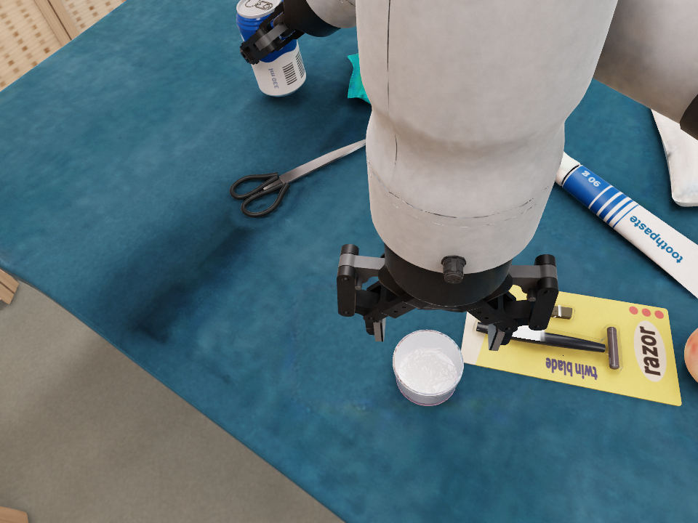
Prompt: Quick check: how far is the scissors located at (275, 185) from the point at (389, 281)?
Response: About 32.4 cm.

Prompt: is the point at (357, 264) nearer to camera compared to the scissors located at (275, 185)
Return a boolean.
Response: True

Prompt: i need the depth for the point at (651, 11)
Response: About 18.3 cm.

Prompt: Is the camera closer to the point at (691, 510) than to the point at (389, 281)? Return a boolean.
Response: False

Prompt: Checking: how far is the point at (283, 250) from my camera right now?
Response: About 57.6 cm.

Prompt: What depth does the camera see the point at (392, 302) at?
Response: About 35.2 cm.

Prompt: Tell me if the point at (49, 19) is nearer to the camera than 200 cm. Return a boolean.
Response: True

